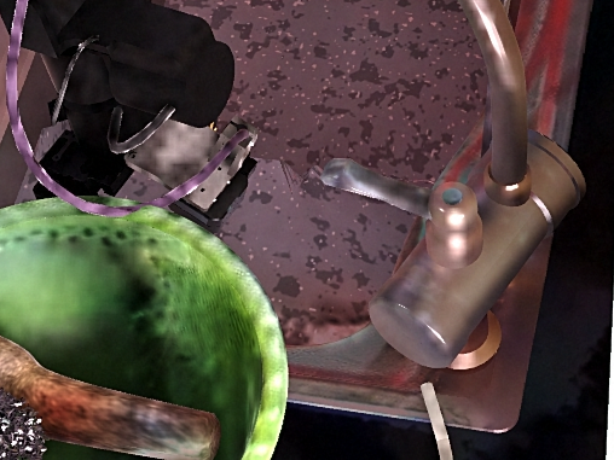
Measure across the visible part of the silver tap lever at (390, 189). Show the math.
True size ≈ 6.5 cm
Edges: (323, 166), (429, 202)
Size in the image = √((429 − 323)² + (202 − 166)²) = 112 px
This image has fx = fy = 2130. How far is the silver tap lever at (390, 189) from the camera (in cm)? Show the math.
Distance from the camera = focal length × true size / size in the image = 2130 × 6.5 / 112 = 123.6 cm
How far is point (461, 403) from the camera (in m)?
1.328
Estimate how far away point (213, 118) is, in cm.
136.0
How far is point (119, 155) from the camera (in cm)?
142.8
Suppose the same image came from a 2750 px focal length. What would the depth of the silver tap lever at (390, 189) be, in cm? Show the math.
Distance from the camera = focal length × true size / size in the image = 2750 × 6.5 / 112 = 159.6 cm
